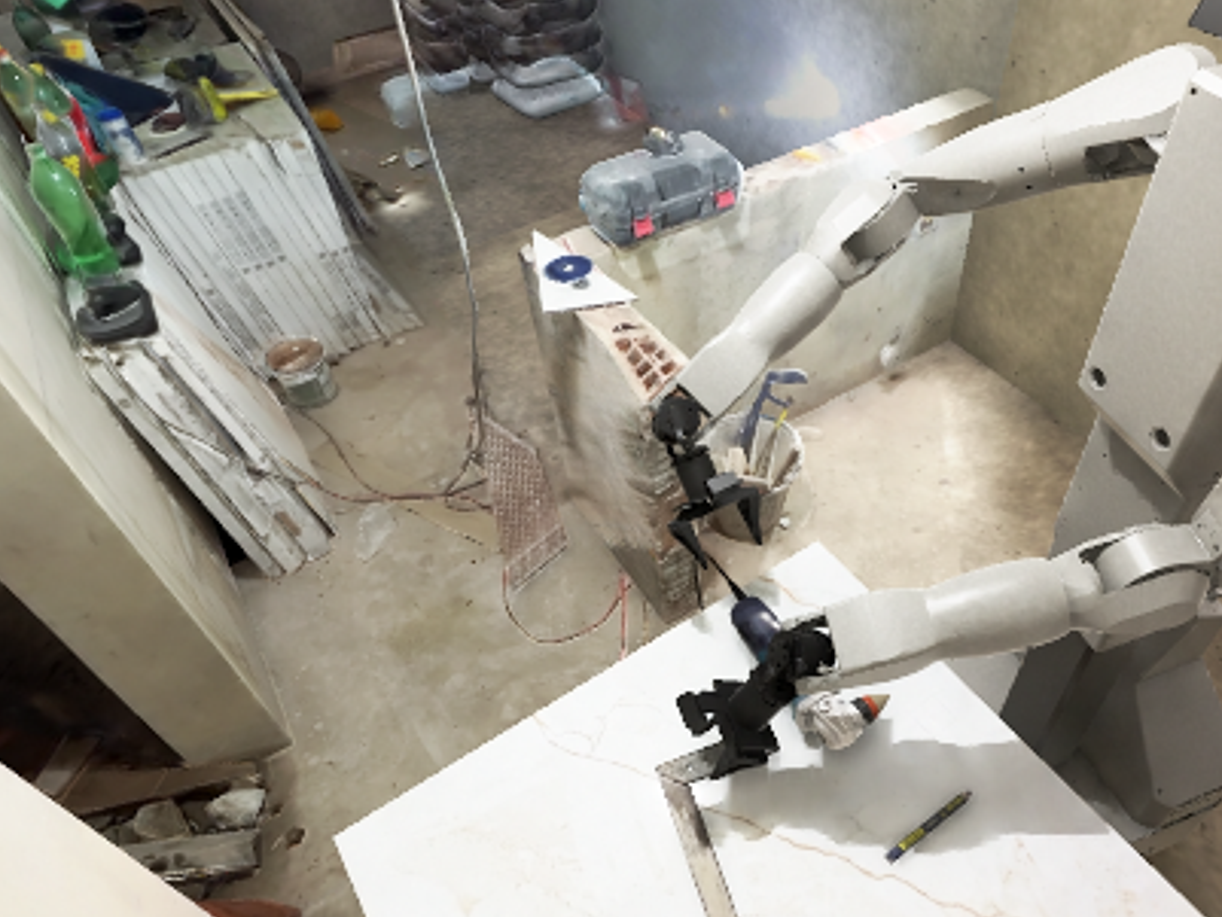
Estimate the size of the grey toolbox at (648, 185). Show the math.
Real span ≈ 36.7 cm
Endpoints: (584, 210), (730, 154)
Span in pixels = sqrt((730 - 584)^2 + (210 - 154)^2) = 156 px
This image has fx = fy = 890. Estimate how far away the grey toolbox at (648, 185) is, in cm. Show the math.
Distance = focal length * real span / span in pixels = 890 * 36.7 / 156 = 209.4 cm
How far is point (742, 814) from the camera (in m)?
1.18
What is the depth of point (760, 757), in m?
1.15
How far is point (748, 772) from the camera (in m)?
1.22
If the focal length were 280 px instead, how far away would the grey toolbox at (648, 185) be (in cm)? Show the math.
Distance = focal length * real span / span in pixels = 280 * 36.7 / 156 = 65.9 cm
